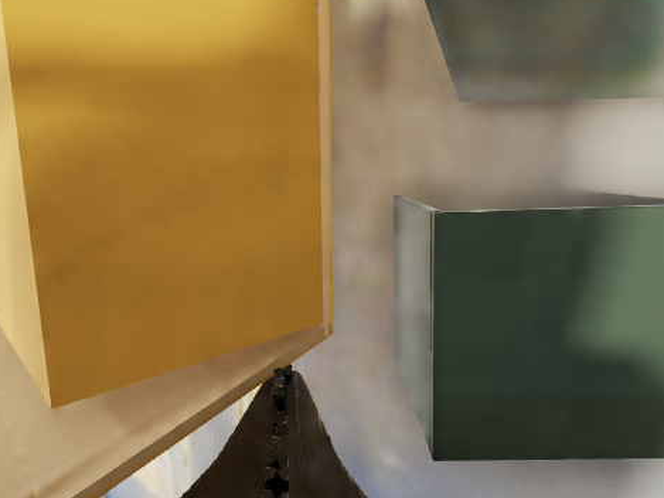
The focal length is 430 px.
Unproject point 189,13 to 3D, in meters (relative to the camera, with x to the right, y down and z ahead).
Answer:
(-0.022, -0.036, 0.064)

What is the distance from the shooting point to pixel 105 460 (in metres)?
0.07

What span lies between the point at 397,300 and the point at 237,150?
61 mm

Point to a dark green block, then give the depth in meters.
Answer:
[503,330], 0.076 meters

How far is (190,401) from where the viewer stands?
7.5 cm

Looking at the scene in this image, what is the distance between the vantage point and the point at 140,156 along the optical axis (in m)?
0.06

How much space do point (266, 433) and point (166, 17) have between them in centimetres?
6.4

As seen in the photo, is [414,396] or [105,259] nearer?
[105,259]

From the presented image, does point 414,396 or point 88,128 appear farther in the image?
point 414,396

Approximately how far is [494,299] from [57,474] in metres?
0.07

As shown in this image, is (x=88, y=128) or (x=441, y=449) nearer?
(x=88, y=128)

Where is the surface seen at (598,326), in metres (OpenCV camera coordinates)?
(0.045, 0.013, 0.076)

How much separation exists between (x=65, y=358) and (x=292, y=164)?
4.8 centimetres

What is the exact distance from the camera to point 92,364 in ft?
0.21

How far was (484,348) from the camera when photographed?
0.251 feet

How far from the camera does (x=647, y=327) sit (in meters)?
0.08

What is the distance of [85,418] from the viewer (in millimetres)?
75

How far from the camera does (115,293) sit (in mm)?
63
